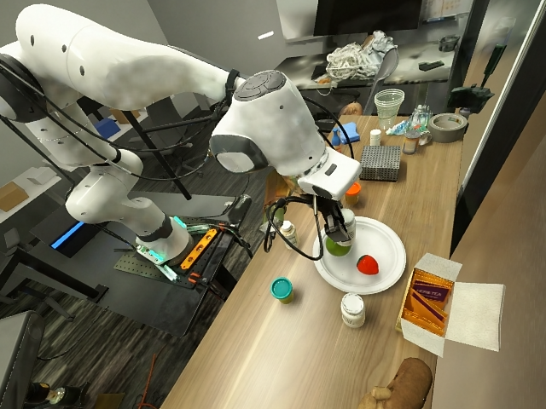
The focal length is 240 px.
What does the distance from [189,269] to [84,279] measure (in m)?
0.523

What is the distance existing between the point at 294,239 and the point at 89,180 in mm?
575

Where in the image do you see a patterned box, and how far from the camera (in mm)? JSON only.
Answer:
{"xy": [386, 164], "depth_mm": 713}

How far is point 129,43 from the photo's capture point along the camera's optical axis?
35.4 centimetres

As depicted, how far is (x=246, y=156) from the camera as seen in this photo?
0.346m

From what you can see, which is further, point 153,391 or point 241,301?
point 153,391

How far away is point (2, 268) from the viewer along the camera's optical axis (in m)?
0.659

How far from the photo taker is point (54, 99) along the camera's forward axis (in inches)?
16.47

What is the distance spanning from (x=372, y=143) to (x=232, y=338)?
0.763m

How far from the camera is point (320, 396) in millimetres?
442

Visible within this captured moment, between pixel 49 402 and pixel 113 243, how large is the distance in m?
0.891

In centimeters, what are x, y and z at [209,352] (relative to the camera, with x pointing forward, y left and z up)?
(54.3, 14.5, -33.8)

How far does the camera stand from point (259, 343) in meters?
0.528

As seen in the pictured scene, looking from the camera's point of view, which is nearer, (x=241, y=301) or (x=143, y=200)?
(x=241, y=301)

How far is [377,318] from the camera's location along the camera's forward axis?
503mm

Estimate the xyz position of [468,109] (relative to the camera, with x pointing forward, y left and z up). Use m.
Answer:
(0.847, -0.698, 0.339)

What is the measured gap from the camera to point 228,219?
104.1cm

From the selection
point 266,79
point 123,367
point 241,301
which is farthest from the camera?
point 123,367

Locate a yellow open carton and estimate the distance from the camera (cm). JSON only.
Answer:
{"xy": [467, 320], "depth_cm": 38.5}
